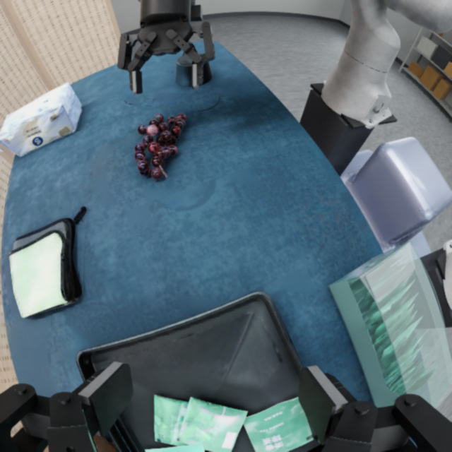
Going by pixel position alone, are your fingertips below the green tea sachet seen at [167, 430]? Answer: no
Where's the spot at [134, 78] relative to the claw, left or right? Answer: left
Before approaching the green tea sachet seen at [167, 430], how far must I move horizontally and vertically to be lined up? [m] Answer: left: 0.073 m, down: 0.179 m
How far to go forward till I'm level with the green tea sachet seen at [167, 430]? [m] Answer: 0.130 m
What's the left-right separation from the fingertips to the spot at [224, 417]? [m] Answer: right: 0.004 m
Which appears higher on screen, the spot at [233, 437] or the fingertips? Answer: the fingertips
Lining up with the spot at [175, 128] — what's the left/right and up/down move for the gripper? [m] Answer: left: 0.082 m, up: 0.280 m
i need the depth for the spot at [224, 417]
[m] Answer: 0.209 m
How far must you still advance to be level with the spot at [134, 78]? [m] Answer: 0.128 m
